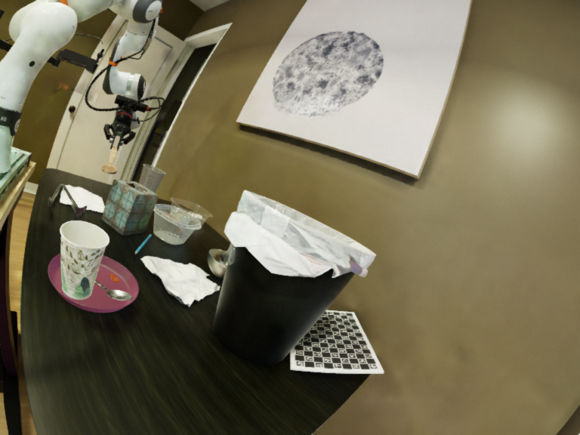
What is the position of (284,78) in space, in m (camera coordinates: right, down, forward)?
(-0.026, -0.642, 1.092)

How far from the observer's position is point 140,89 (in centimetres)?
83.0

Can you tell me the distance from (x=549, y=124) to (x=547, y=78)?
0.188m

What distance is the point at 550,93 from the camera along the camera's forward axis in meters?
0.466

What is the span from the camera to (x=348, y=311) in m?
0.772

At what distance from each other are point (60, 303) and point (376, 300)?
0.777m

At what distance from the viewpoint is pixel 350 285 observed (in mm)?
786

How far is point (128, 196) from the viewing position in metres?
0.631

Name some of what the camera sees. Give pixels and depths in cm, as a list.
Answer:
- white patterned paper cup [76, 266]: 30.2 cm
- tissue box [137, 209]: 65.9 cm
- crumpled white tissue [182, 288]: 56.1 cm
- trash bin [282, 295]: 38.8 cm

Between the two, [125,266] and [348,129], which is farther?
[348,129]

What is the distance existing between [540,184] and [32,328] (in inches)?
44.51

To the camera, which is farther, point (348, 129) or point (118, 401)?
point (348, 129)

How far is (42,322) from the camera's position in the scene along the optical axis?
23.3 centimetres

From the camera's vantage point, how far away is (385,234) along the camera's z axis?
75.3cm

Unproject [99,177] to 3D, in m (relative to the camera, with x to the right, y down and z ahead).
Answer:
(-1.973, -0.410, 2.176)

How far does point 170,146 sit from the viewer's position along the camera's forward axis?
1688mm

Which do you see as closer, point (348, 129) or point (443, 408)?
point (443, 408)

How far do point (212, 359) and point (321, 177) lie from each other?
0.705m
